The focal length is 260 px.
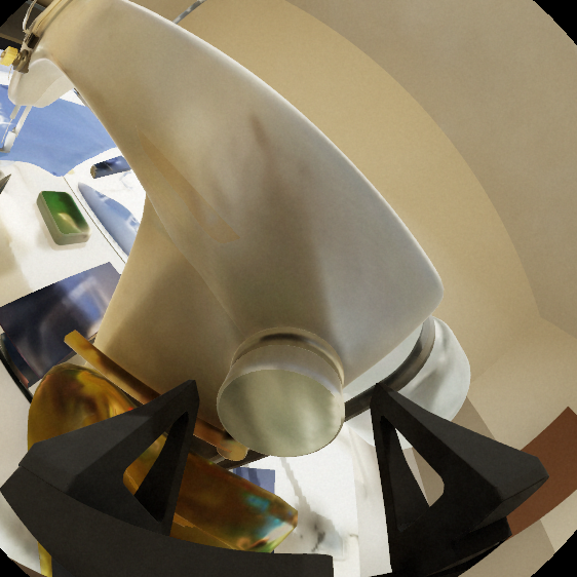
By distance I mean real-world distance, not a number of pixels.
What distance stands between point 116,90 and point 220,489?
232 mm

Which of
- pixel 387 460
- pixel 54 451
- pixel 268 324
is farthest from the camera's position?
pixel 268 324

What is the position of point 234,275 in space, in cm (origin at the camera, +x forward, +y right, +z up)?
(10.8, -2.2, 0.5)

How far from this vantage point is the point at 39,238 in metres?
0.166

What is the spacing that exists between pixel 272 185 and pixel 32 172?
32.8cm

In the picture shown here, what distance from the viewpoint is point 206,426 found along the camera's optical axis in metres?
0.117

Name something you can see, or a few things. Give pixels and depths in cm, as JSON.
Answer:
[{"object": "short cylindrical knob", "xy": [265, 375], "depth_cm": 8.5}, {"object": "thin brown bar", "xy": [130, 385], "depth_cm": 11.0}, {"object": "green rounded block", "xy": [58, 210], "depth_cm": 18.8}]

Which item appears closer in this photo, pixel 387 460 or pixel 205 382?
pixel 387 460

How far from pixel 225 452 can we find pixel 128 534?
0.323 feet

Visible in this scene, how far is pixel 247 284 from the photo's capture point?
10.8cm

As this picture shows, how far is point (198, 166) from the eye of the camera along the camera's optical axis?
0.327 ft

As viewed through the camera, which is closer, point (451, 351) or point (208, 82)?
point (208, 82)

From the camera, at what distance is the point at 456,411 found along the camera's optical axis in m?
0.116

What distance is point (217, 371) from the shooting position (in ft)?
0.390

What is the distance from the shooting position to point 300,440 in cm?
9.3

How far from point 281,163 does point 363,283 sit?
0.059m

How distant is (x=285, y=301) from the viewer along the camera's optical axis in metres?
0.108

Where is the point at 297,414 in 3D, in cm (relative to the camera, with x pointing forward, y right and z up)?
(8.9, 0.3, -4.6)
